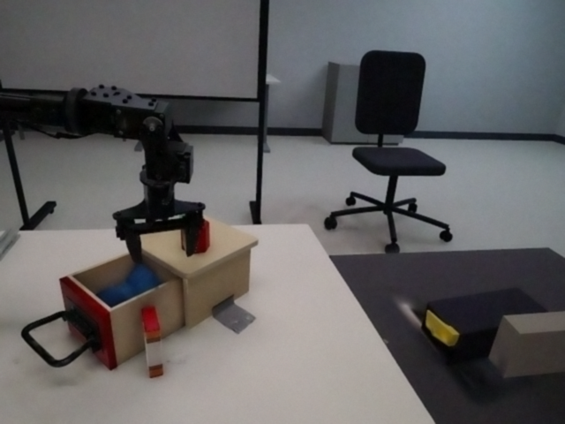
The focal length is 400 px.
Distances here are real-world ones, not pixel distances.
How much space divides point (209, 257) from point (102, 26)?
1772mm

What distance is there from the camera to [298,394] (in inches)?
19.50

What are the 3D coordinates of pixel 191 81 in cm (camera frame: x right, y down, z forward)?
(-47.0, -67.0, 203.8)

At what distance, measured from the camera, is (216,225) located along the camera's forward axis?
2.231ft

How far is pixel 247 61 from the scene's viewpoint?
2.038 metres

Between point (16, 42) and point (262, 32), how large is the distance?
1161mm

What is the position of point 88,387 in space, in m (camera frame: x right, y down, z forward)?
(-0.238, 0.215, 0.486)

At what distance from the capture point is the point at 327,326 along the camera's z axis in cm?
61.6

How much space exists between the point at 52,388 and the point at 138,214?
0.804 ft

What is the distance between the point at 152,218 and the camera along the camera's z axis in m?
0.446

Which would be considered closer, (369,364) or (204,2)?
(369,364)

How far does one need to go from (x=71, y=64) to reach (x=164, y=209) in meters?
1.871

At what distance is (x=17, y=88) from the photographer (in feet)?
6.350

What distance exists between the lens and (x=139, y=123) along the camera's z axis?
0.384 metres

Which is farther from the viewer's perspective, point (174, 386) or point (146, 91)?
point (146, 91)

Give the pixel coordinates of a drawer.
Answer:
[111,330]

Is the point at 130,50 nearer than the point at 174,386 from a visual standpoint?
No

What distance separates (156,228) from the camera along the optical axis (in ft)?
1.532
